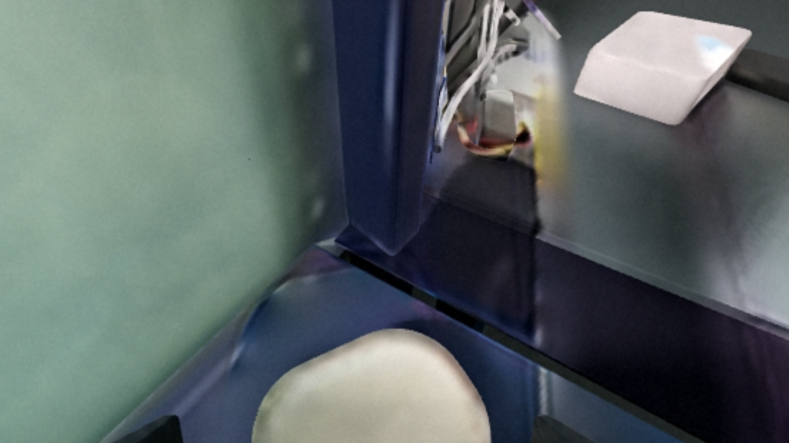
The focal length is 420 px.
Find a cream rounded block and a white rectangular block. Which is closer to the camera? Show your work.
Cream rounded block: at (423, 426), depth ≈ 10.2 cm
White rectangular block: at (685, 62), depth ≈ 21.7 cm
Depths: 10.2 < 21.7
Answer: cream rounded block
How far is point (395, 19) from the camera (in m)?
0.107
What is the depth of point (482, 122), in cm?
20.2
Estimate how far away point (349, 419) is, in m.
0.103
